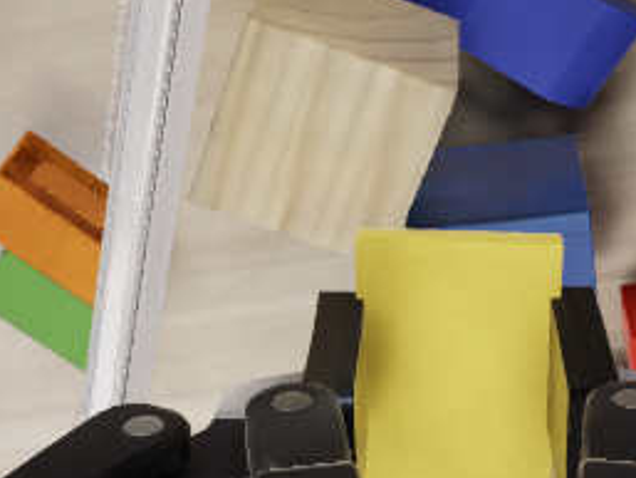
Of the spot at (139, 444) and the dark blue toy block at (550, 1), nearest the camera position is the spot at (139, 444).
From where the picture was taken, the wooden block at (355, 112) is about 0.30 m away.
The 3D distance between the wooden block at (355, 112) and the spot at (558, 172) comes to 0.09 m.
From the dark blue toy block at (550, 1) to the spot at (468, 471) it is 0.17 m.
